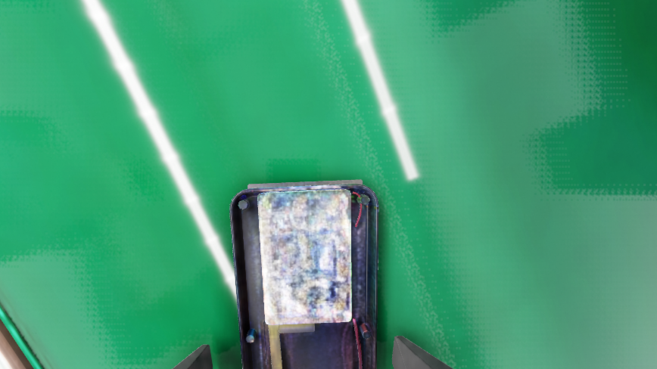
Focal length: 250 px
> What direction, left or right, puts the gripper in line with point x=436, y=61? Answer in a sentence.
Aligning the TCP with point x=436, y=61 requires a shift to the right.
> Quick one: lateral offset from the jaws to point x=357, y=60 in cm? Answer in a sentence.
Seen from the wrist camera, point x=357, y=60 is offset from the fingertips by 2.1 cm right.
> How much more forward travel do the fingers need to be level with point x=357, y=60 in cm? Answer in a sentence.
The forward offset of point x=357, y=60 from the gripper's fingertips along the gripper's axis is 2.3 cm.
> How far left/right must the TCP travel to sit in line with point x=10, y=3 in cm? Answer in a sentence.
Taken left-right from the claw, point x=10, y=3 is located 10.5 cm left.
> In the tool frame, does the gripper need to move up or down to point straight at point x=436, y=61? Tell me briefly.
Shift up.
